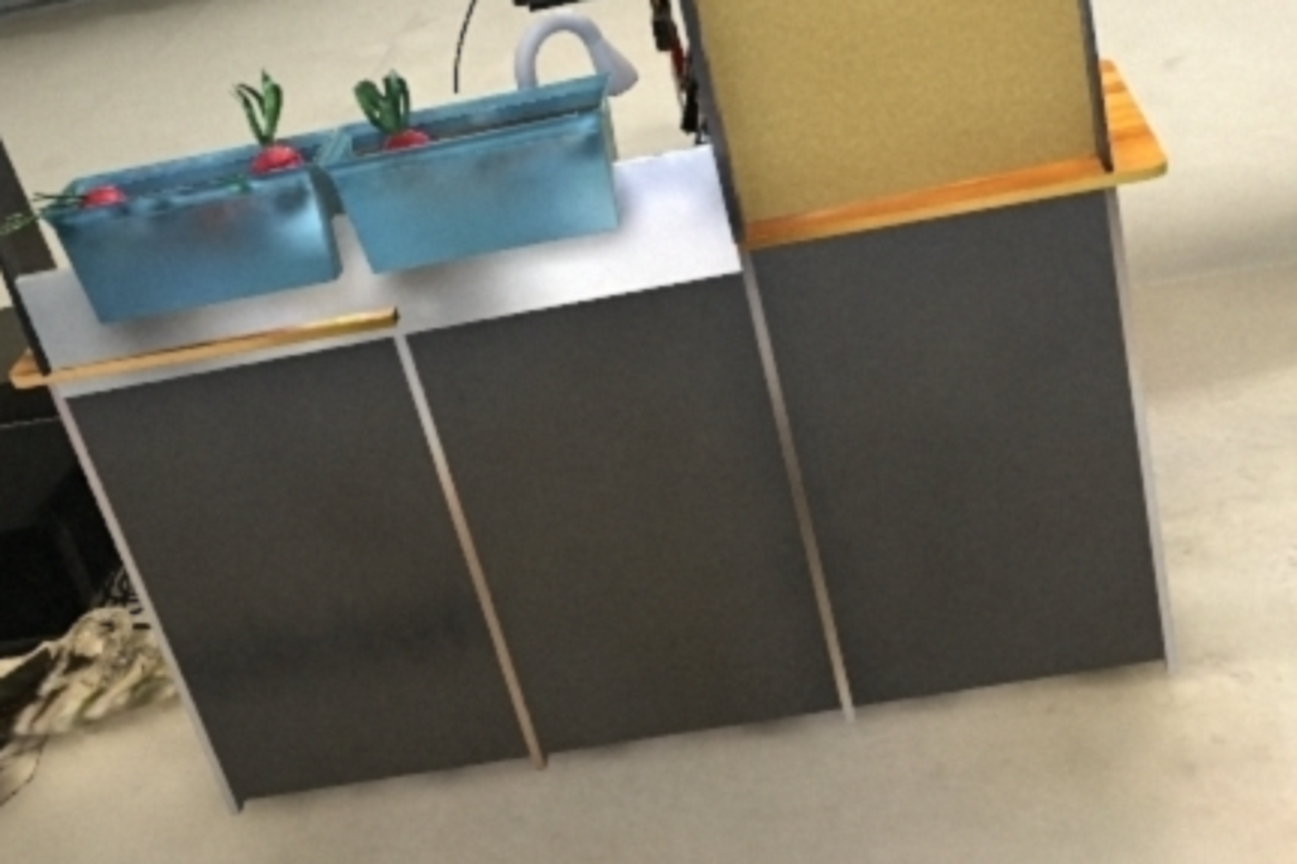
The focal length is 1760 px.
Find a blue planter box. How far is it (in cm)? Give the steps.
Position in the image: (528, 164)
Endpoints: (343, 204), (616, 149)
Span in pixels = √((616 − 343)² + (204 − 149)²) = 278 px
Physical span ≈ 25.0 cm
Depth = focal length × physical span ÷ span in pixels = 1760 × 25.0 ÷ 278 = 158.3 cm
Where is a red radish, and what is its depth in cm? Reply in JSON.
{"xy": [392, 118], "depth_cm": 155.7}
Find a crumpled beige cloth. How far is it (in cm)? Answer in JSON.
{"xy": [73, 684], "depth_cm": 215.6}
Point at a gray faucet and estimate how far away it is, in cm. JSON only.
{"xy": [525, 76], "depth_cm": 162.5}
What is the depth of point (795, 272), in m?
1.626
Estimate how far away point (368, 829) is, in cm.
186.3
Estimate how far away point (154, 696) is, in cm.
212.7
